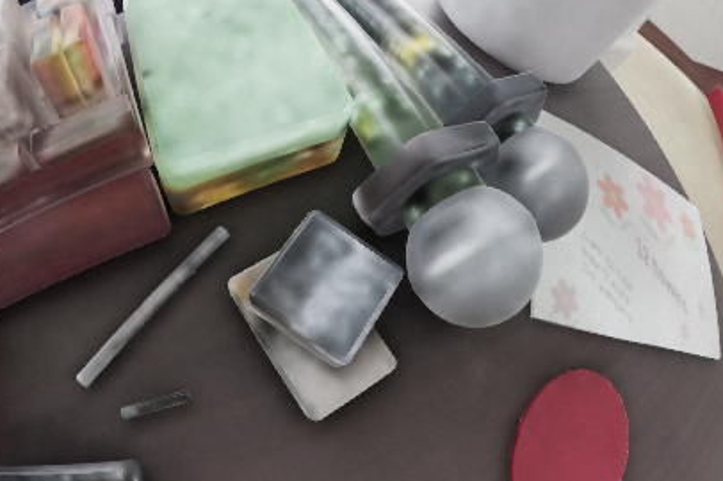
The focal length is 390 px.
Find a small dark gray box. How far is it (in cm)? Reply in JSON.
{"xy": [317, 262], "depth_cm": 13.8}
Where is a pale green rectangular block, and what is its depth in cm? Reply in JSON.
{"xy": [251, 81], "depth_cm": 15.1}
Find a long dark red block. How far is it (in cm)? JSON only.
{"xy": [81, 243], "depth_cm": 13.6}
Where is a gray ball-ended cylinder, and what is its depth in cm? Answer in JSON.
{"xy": [414, 159], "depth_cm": 12.8}
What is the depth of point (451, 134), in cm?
13.0
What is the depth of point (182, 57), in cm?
15.1
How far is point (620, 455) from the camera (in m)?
0.156
